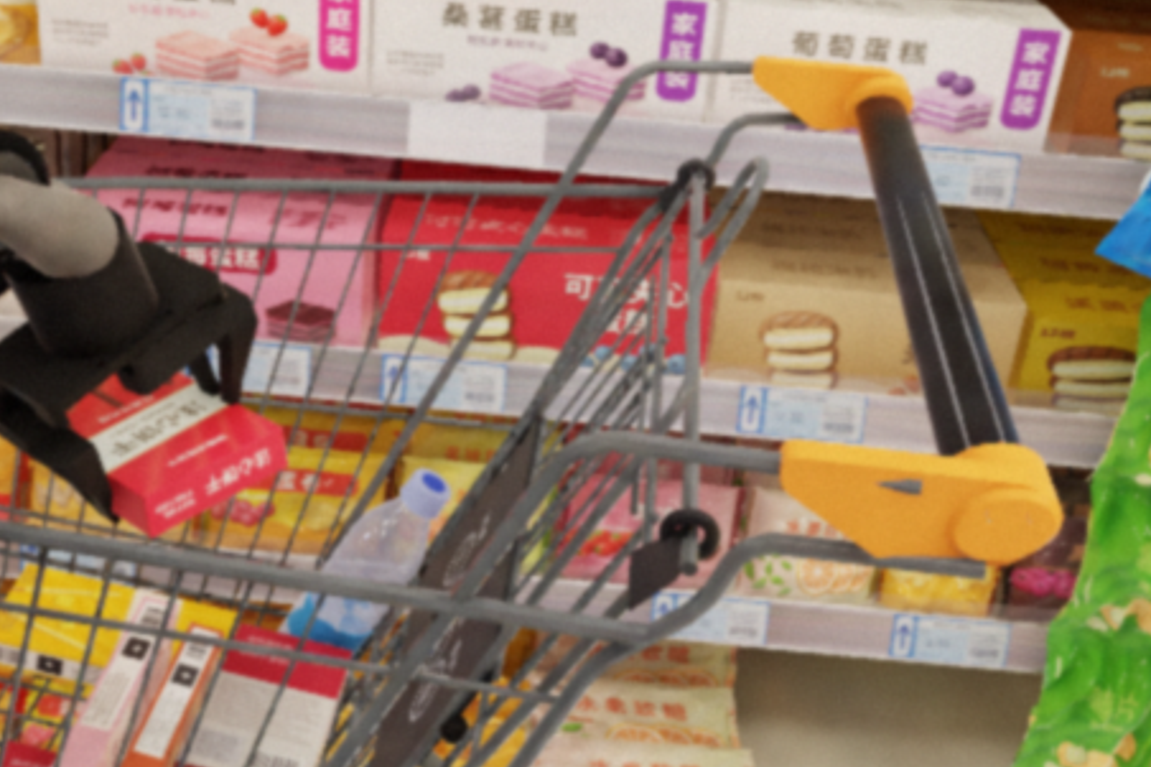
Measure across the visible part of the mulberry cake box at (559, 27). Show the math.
Physical size ≈ 22.8 cm
Opposite edges: (374, 12), (712, 40)
Size in pixels = √((712 − 374)² + (40 − 12)²) = 339 px
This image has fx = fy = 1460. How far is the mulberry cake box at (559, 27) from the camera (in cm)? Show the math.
Distance = focal length × physical size ÷ size in pixels = 1460 × 22.8 ÷ 339 = 98.2 cm
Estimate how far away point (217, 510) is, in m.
1.19
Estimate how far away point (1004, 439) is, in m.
0.53
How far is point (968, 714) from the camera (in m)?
1.41
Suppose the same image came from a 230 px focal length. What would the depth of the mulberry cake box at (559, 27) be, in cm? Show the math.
Distance = focal length × physical size ÷ size in pixels = 230 × 22.8 ÷ 339 = 15.5 cm
